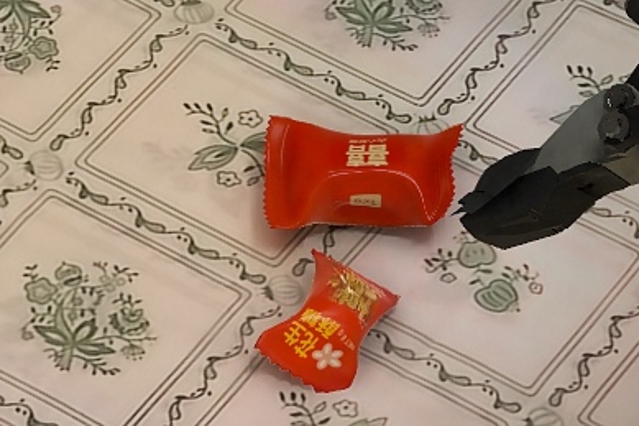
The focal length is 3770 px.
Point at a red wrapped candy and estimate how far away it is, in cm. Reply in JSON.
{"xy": [332, 308], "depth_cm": 121.9}
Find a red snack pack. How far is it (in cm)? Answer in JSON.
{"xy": [352, 175], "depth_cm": 124.8}
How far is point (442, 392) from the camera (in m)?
1.219
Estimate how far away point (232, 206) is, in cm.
127.3
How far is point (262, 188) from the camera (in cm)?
127.9
